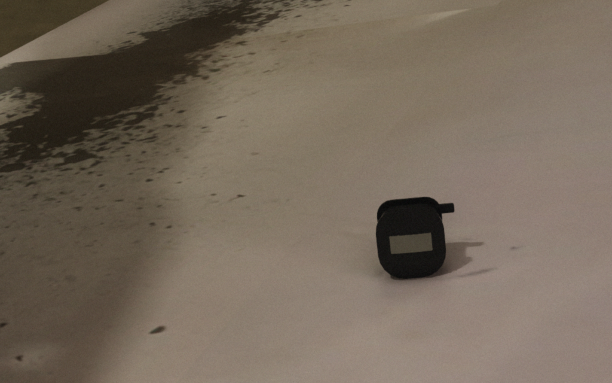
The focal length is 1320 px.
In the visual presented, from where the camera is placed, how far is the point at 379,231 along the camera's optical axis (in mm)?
567

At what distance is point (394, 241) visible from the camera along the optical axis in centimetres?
56.7

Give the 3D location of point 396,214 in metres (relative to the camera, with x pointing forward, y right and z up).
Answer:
(0.564, 0.039, -0.010)

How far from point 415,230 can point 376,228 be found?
1.7 centimetres

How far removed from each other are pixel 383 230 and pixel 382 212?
0.69 inches

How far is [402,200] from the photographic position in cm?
58.0

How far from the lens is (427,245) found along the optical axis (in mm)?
566

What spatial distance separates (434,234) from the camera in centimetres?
56.6

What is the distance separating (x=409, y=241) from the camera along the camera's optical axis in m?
0.566

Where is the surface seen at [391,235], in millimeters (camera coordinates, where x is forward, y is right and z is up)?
(567, 37, -19)

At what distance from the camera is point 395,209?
563 mm

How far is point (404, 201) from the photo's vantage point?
58.0cm

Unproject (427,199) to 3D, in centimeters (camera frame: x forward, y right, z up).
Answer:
(57.9, 5.3, -0.4)

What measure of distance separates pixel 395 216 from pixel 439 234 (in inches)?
0.81

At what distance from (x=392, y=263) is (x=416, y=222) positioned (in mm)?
21

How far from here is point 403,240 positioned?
0.566m
